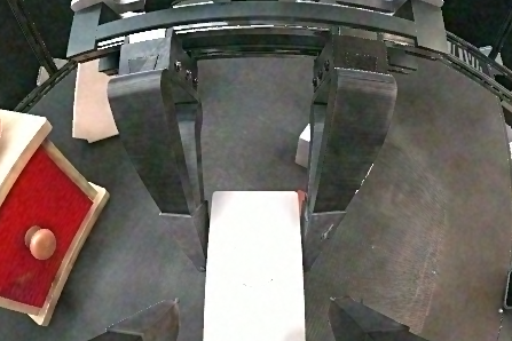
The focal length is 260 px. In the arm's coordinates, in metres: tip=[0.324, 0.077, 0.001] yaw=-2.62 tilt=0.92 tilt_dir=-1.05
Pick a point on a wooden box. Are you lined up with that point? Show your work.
Wooden box: at (13, 266)
Spot straight below the gripper: (254, 308)
Gap right in the picture ≈ -0.187 m
Gap up in the picture ≈ 0.010 m
Picture right, in the arm's axes = (cos(yaw), sin(yaw)) = (cos(-2.62), sin(-2.62)) = (-0.867, -0.498)
Picture up, in the arm's axes = (-sin(yaw), cos(yaw)) = (0.498, -0.867)
Move = gap right × picture right + gap up × picture up = -0.187 × (-0.867, -0.498) + 0.010 × (0.498, -0.867) = (0.167, 0.084) m
Goal = tip + move = (0.324, 0.077) + (0.167, 0.084) = (0.491, 0.161) m
Distance to move = √(0.167² + 0.084²) = 0.187 m
Lined up (within 0.02 m)? 0.187 ≥ 0.02, so no
